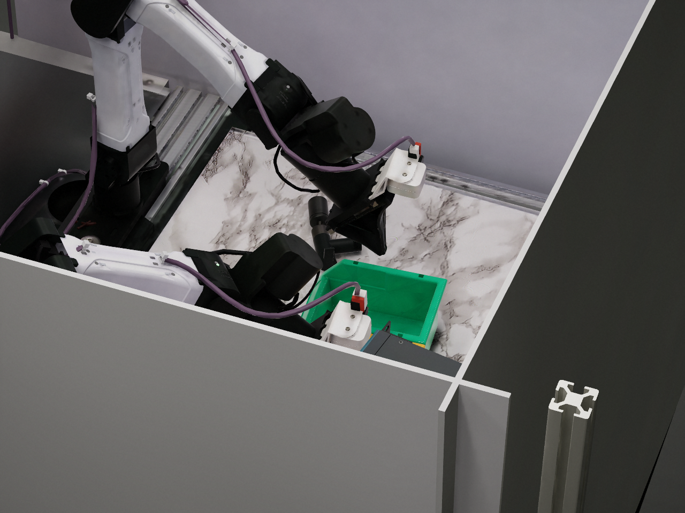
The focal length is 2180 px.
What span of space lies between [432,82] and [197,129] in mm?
361

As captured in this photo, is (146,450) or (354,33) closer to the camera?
(146,450)

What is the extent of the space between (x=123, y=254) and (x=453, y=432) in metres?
0.939

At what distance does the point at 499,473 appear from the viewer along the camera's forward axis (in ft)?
5.370

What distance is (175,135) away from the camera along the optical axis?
3184 mm

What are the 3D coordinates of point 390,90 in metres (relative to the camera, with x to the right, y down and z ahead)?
(0.068, -0.237, 3.106)

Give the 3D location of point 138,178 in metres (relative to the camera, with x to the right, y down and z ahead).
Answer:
(-0.286, -0.110, 3.066)

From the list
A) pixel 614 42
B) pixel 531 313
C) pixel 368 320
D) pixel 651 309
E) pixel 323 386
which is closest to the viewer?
pixel 323 386

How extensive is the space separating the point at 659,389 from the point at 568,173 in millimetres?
967

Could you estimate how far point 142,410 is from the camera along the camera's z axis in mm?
1744

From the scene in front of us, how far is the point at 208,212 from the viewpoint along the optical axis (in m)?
3.049

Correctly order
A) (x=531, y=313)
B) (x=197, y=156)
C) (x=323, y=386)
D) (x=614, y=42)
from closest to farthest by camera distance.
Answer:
(x=323, y=386) → (x=531, y=313) → (x=614, y=42) → (x=197, y=156)

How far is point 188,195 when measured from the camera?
3075mm

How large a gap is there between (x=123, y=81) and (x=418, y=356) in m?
0.623

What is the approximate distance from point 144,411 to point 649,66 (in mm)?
571

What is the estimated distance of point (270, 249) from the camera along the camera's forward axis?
257.6cm

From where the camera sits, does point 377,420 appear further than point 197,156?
No

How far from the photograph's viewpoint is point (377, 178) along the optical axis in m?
2.742

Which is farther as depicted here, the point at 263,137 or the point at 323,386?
the point at 263,137

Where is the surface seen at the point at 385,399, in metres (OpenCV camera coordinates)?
(0.032, 0.107, 1.627)

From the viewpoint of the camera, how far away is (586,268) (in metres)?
1.948

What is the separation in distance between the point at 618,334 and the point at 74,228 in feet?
3.310

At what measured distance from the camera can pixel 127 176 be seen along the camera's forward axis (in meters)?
2.926
